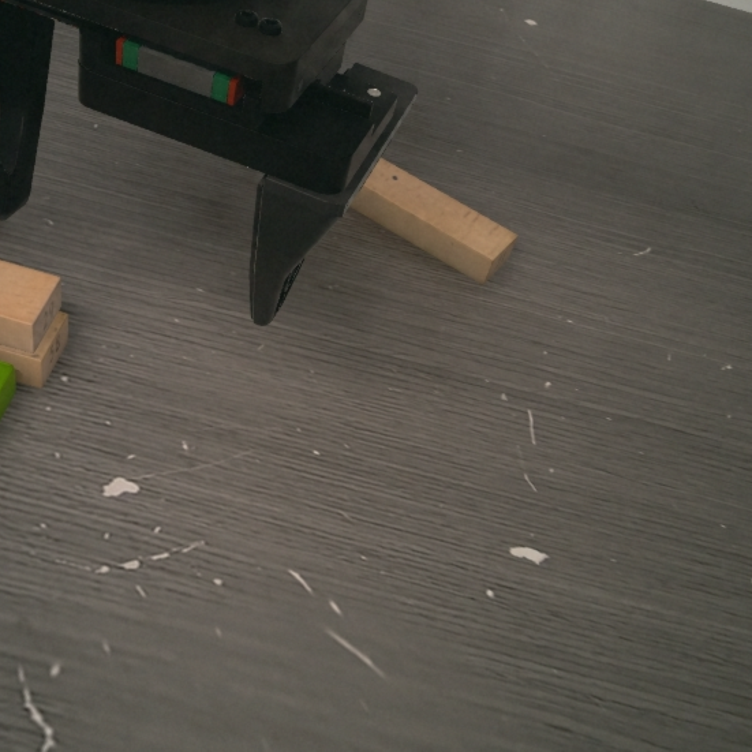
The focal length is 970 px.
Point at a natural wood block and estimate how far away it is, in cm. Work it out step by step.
Position in the image: (446, 239)
Opposite edges: (419, 248), (449, 196)
Apparent size = sqrt((449 - 419)**2 + (248 - 196)**2) = 60 px
Physical size ~ 2.8 cm
Depth = focal length * physical size / apparent size = 970 * 2.8 / 60 = 45.3 cm
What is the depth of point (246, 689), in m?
0.276
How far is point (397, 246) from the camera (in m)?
0.424
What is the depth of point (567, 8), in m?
0.621
